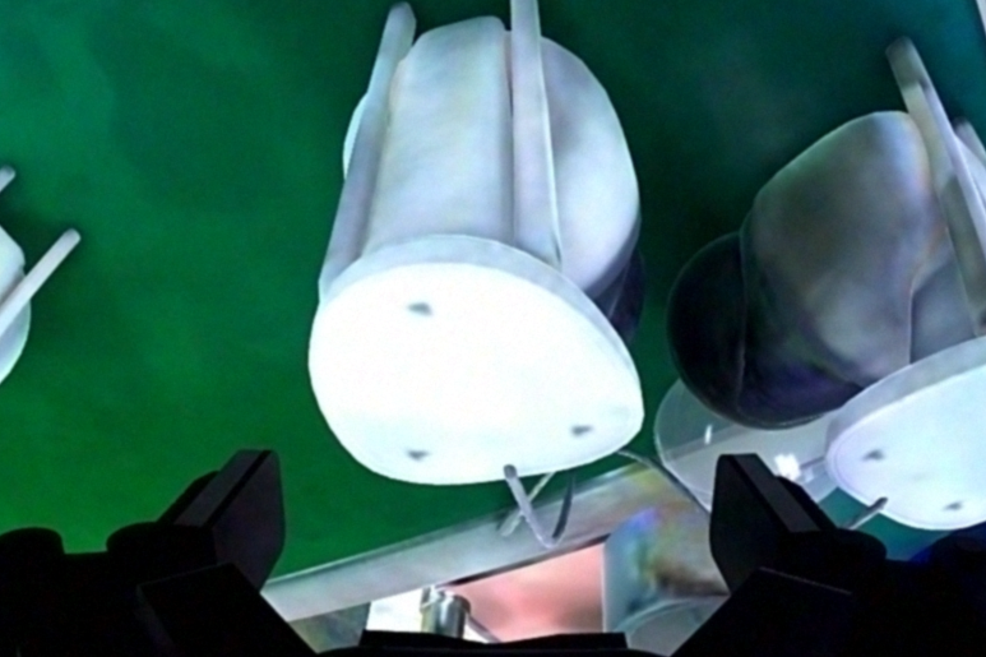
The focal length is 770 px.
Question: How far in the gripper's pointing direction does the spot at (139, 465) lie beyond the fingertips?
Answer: 24.8 centimeters.

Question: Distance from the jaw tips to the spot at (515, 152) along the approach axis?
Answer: 3.1 centimeters.

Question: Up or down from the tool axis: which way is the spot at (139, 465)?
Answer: Down.

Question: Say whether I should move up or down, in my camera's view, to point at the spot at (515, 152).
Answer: Up.

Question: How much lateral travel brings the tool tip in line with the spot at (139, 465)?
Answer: Left: 21.4 centimeters.

